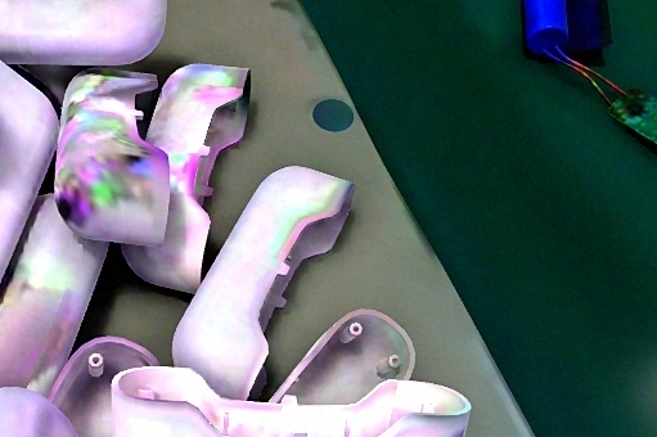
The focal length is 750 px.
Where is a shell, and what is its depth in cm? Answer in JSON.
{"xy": [103, 165], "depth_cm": 21.1}
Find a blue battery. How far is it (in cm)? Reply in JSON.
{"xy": [547, 26], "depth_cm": 33.4}
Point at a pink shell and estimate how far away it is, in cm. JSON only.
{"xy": [246, 285], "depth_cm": 23.4}
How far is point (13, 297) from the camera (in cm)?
21.3
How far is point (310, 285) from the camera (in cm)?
26.8
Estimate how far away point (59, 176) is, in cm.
21.4
